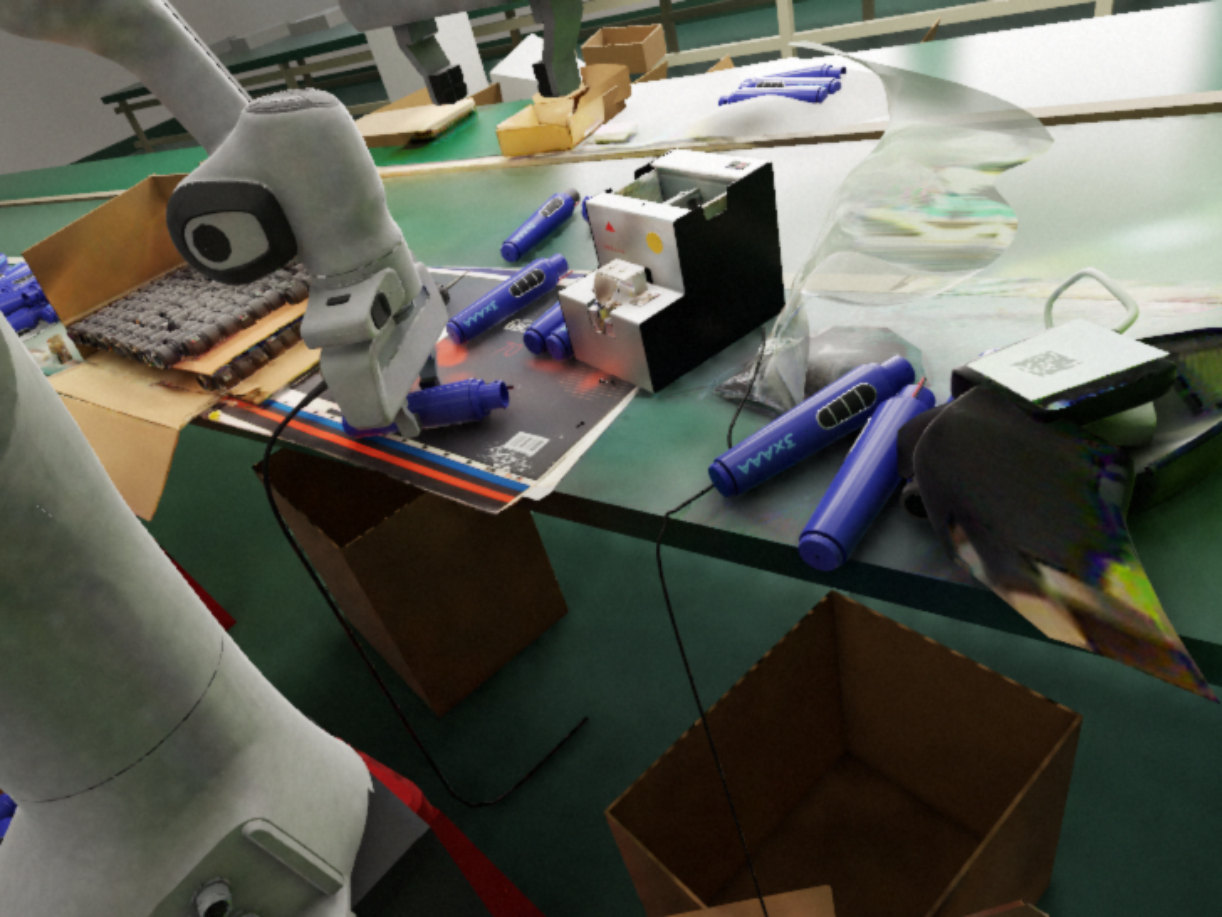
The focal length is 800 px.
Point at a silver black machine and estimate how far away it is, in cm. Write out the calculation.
Pixel: (684, 284)
Endpoints: (567, 329), (776, 202)
Apparent size = √((776 − 567)² + (329 − 202)²) = 245 px
Actual size ≈ 22.2 cm
Distance = focal length × actual size / apparent size = 800 × 22.2 / 245 = 72.5 cm
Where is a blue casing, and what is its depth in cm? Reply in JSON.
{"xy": [452, 408], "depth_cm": 76.3}
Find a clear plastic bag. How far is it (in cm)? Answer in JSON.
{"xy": [924, 180], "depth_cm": 60.4}
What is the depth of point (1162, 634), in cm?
39.8
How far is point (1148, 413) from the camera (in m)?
0.490
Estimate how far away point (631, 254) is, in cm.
73.6
